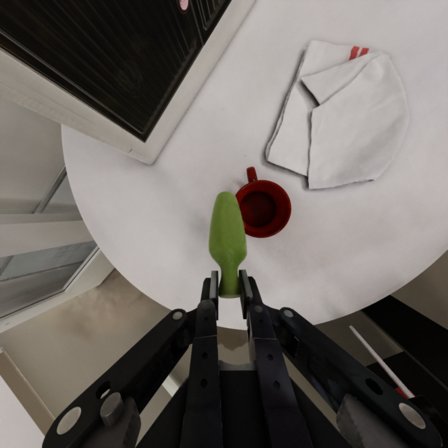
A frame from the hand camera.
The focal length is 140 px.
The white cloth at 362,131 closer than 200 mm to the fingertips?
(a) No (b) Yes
(a)
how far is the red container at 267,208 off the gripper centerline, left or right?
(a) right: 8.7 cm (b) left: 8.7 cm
(a)
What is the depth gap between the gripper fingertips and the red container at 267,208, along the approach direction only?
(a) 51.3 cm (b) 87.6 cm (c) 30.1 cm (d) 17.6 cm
(d)
